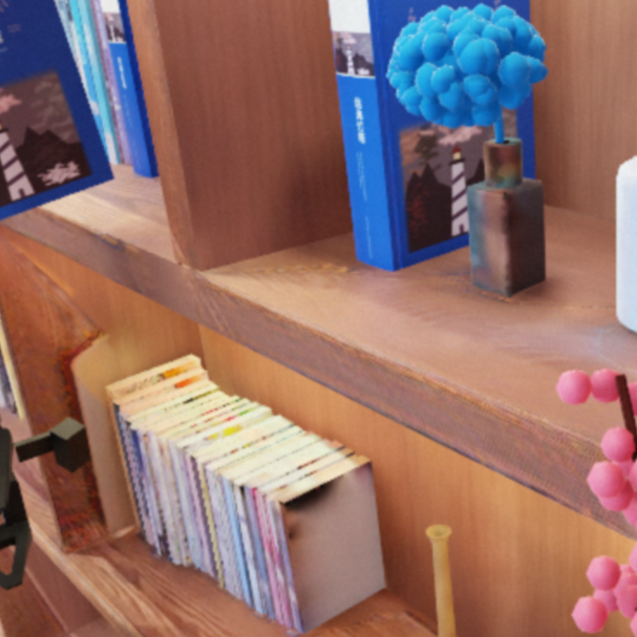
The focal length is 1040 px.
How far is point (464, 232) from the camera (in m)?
0.829
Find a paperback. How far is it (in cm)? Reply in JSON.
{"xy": [92, 42], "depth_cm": 118.5}
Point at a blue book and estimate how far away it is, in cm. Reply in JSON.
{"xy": [9, 141], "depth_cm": 88.3}
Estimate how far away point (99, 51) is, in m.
1.192
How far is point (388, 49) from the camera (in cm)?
73.7
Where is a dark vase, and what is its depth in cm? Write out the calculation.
Location: (508, 196)
Edges: (502, 142), (510, 297)
Size in the image = √((510 - 502)² + (297 - 142)²) = 155 px
Real size ≈ 10.5 cm
Depth = focal length · real size / size in the image = 1040 · 10.5 / 155 = 70.5 cm
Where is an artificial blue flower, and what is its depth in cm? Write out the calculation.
Location: (502, 63)
Edges: (396, 41), (532, 84)
Size in the image = √((532 - 396)² + (84 - 41)²) = 143 px
Real size ≈ 8.9 cm
Depth = focal length · real size / size in the image = 1040 · 8.9 / 143 = 64.7 cm
